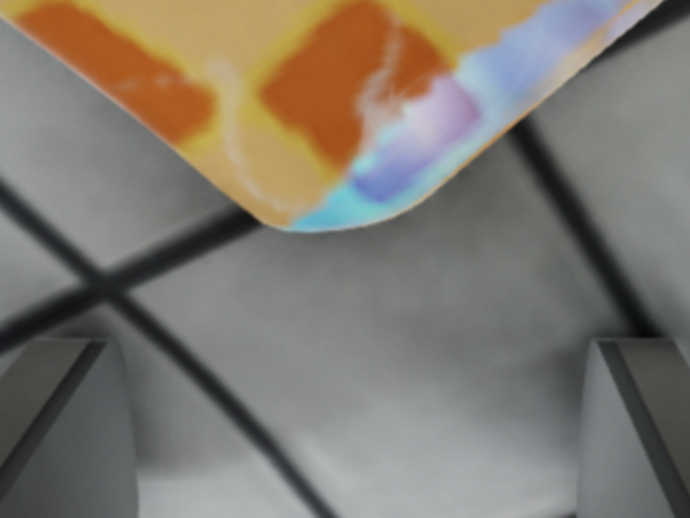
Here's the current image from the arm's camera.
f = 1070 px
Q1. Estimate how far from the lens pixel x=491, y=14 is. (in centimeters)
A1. 4.9 cm.

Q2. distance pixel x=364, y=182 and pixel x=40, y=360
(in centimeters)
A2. 4.4 cm.

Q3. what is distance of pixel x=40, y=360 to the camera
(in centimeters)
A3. 8.9 cm.

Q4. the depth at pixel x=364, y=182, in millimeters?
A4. 56 mm.

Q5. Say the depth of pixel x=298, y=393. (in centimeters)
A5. 10.1 cm.

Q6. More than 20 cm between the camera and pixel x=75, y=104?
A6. No.

